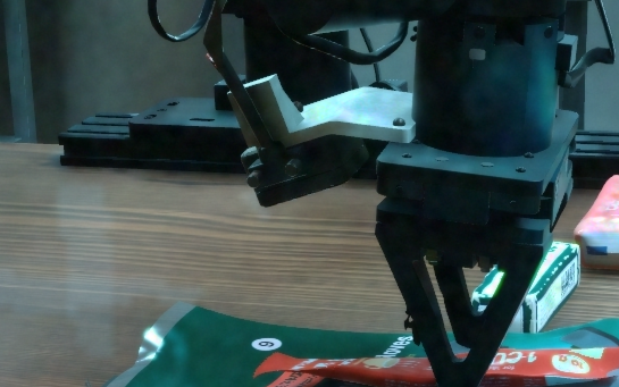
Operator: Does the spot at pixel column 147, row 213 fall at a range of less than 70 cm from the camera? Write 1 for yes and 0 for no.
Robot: 0
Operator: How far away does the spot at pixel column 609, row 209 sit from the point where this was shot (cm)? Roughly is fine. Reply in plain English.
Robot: I'd say 120 cm.
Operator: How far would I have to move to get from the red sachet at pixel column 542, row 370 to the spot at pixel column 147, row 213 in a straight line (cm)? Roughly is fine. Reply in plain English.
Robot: Roughly 41 cm in a straight line.
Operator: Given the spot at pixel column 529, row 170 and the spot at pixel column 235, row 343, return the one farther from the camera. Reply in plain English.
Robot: My answer is the spot at pixel column 235, row 343.
